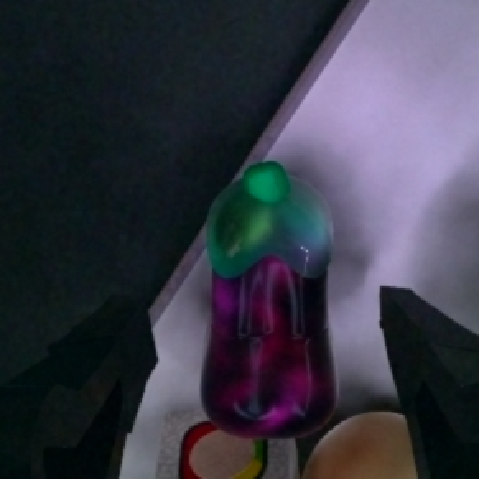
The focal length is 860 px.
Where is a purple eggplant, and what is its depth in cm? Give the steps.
Location: (293, 389)
Edges: (212, 300), (327, 300)
Apparent span = 327 - 212 = 115 px
Actual span ≈ 2.7 cm
Depth = focal length · actual span / apparent span = 860 · 2.7 / 115 = 20.2 cm
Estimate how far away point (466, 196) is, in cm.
21.3
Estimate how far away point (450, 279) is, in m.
0.227
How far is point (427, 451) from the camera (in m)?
0.179
